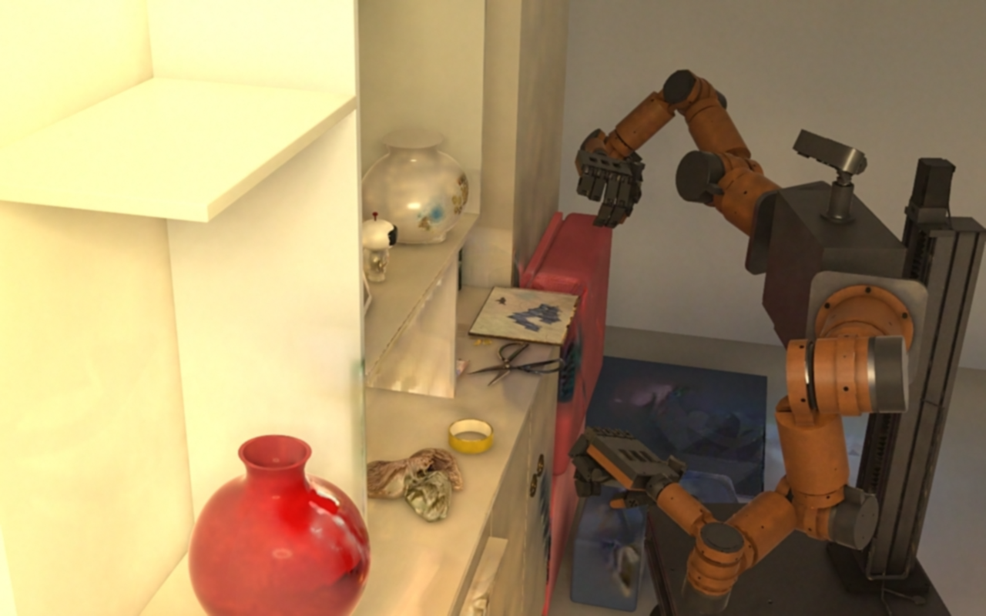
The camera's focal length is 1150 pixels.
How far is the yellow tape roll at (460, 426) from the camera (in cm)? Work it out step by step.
Actual size ≈ 7.9 cm
Edge pixels: (448, 436), (492, 436)
Size in pixels = 492 - 448 = 44 px
Distance = focal length · actual size / size in pixels = 1150 · 7.9 / 44 = 206.5 cm
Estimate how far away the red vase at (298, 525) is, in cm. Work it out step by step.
Actual size ≈ 21.0 cm
Edge pixels: (194, 525), (365, 525)
Size in pixels = 365 - 194 = 171 px
Distance = focal length · actual size / size in pixels = 1150 · 21.0 / 171 = 141.2 cm
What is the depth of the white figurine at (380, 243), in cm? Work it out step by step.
Actual size ≈ 10.3 cm
Edge pixels: (380, 219), (380, 281)
Size in pixels = 281 - 219 = 62 px
Distance = focal length · actual size / size in pixels = 1150 · 10.3 / 62 = 191.0 cm
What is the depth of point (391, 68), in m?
2.154
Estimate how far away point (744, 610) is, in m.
2.500
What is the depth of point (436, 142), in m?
2.033
